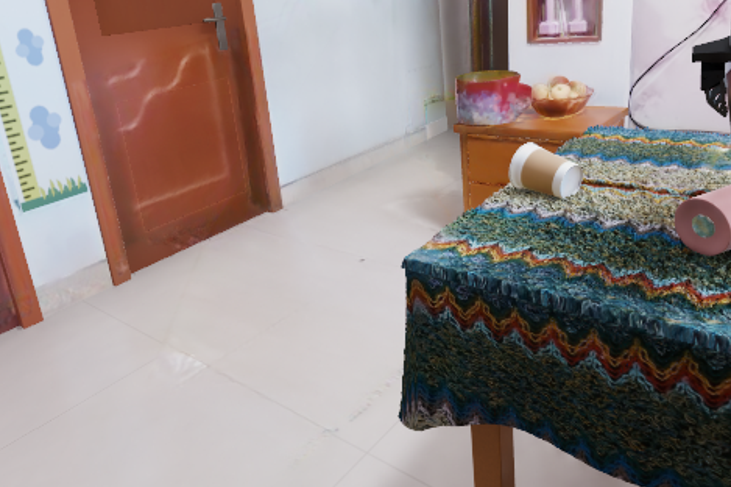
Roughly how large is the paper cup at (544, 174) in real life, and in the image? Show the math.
True size ~ 10.6 cm
Endpoints: (512, 159), (577, 190)
Apparent size = sqrt((577 - 512)**2 + (190 - 159)**2) = 72 px
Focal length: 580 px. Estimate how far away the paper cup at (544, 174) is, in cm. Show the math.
Distance = focal length * true size / apparent size = 580 * 10.6 / 72 = 85.4 cm
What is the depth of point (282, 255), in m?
2.488
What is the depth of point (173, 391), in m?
1.673
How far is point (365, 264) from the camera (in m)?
2.310
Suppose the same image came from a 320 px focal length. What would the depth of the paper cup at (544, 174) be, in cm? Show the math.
Distance = focal length * true size / apparent size = 320 * 10.6 / 72 = 47.1 cm
